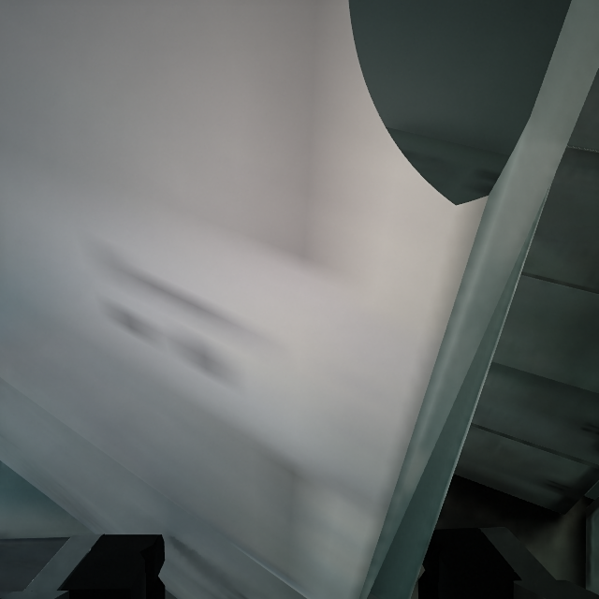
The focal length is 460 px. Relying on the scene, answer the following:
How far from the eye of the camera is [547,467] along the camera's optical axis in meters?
0.317

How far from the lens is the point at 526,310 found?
0.803ft

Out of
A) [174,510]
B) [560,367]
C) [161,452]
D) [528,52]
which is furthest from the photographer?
[560,367]

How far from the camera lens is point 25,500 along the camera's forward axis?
0.138m

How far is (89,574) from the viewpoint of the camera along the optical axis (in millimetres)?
66

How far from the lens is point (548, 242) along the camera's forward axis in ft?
0.716

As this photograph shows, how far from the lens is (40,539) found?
0.430 ft

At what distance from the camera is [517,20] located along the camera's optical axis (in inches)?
4.89

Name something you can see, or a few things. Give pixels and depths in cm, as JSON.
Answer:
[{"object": "box", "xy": [509, 473], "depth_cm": 33.6}]

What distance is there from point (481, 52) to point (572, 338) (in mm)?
172

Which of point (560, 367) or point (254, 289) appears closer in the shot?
point (254, 289)

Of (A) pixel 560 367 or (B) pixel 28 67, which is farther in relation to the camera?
(A) pixel 560 367

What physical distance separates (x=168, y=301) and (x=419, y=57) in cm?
14.1

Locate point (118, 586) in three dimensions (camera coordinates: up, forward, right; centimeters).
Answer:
(-3.9, 6.3, -2.5)

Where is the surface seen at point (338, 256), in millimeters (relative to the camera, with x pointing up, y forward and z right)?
(2, 21, 2)

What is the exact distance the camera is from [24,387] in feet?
0.206

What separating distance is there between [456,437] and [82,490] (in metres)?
0.077
